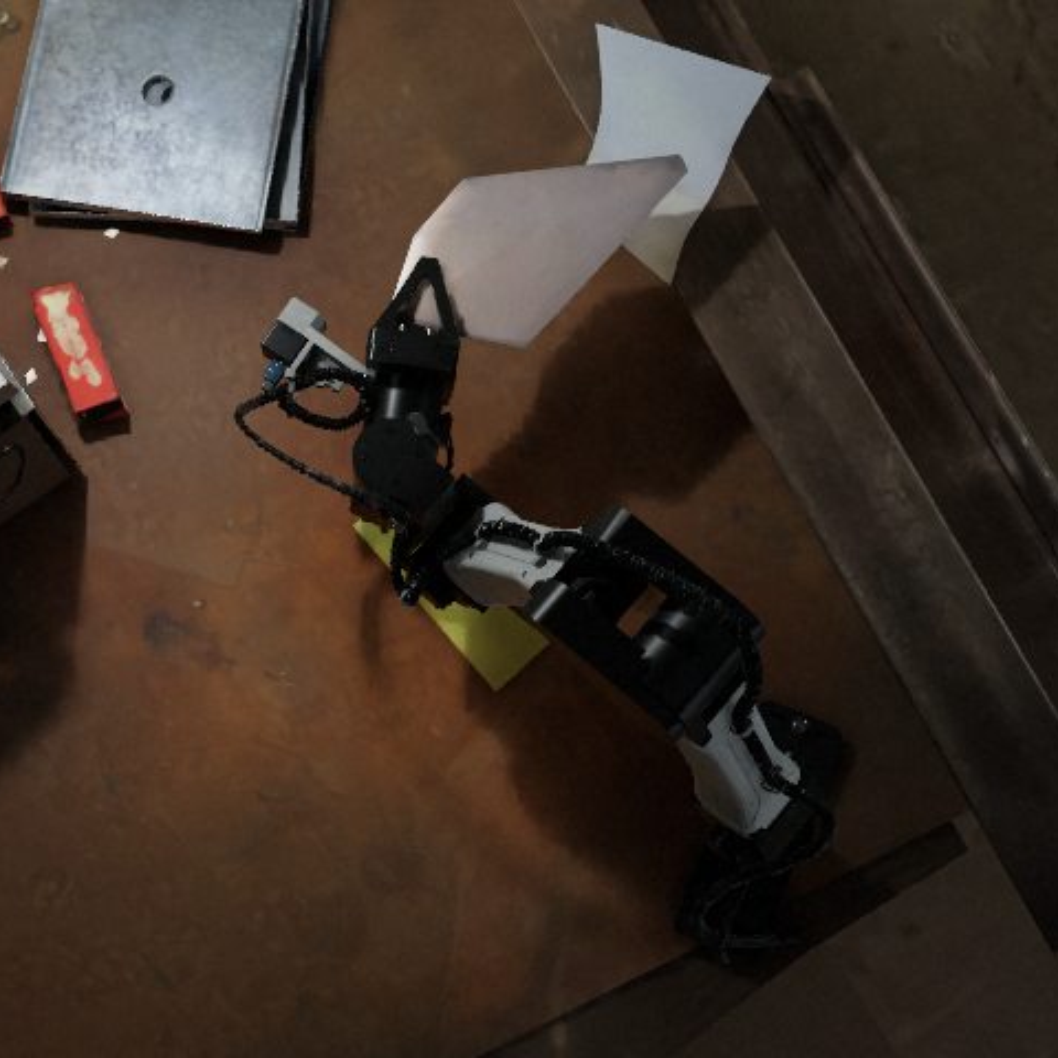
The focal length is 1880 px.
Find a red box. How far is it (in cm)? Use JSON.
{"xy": [60, 300], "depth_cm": 159.7}
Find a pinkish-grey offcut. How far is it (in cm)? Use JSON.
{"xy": [519, 243], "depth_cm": 143.5}
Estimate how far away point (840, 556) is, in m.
1.441
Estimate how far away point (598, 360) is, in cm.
158.6
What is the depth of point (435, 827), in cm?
151.7
